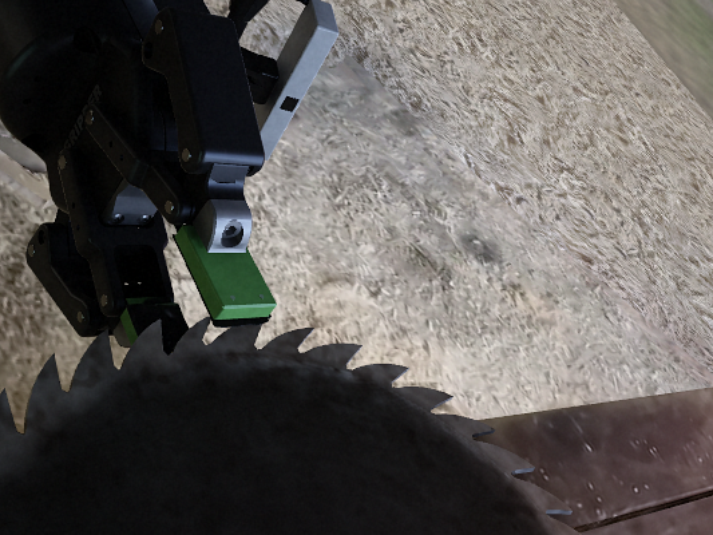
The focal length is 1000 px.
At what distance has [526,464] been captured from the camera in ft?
1.31

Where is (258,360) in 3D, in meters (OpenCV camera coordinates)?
(-0.035, 0.033, 0.353)

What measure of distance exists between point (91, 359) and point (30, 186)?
3.606ft

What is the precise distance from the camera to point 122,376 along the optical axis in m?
0.31

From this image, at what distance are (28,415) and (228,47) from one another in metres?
0.14

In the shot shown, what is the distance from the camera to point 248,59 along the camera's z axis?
1.518 feet

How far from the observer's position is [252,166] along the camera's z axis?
0.34 m

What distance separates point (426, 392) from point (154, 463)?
129 mm

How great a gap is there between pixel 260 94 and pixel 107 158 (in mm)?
117

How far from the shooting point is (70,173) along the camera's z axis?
0.38 metres

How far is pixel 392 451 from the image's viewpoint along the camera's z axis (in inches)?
14.21

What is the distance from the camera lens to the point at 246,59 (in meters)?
0.46

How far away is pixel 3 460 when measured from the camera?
273 mm

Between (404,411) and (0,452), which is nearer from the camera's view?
(0,452)

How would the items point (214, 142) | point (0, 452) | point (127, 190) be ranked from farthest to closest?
point (127, 190)
point (214, 142)
point (0, 452)

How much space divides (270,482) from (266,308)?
5.7 cm

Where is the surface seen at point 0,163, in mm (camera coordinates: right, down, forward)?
(-478, -139, 1340)

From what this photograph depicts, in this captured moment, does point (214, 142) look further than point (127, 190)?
No

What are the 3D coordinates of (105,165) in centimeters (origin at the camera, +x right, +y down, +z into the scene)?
(-9.3, -3.8, 37.1)

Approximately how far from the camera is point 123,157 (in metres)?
0.35

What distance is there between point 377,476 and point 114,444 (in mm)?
97

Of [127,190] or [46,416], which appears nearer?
[46,416]

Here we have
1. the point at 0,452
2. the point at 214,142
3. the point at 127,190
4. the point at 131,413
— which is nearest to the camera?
the point at 0,452
